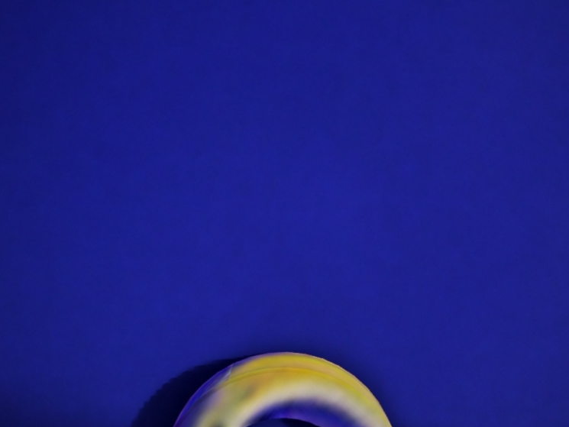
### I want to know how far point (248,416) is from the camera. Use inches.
4.1

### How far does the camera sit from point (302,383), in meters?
0.104

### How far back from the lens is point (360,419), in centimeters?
10.4

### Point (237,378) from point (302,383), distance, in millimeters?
11

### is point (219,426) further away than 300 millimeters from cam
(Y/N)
N

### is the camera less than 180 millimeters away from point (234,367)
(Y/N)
Y

